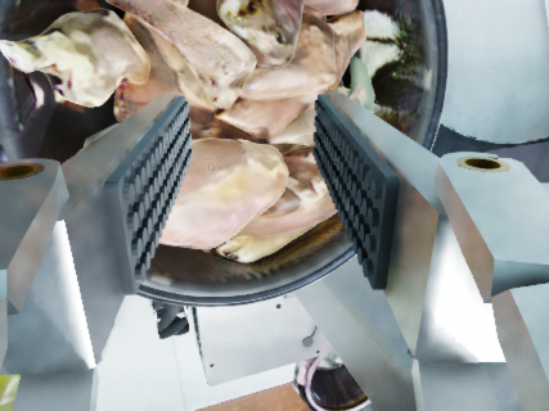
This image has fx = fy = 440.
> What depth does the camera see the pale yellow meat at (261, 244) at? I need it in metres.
0.33 m.
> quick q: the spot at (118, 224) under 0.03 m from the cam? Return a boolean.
False
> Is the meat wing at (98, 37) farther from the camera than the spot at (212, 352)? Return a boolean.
False
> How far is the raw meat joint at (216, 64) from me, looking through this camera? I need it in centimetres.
25 cm.
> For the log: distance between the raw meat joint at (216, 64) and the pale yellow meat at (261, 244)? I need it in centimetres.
14 cm.
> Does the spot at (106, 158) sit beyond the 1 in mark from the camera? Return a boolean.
True
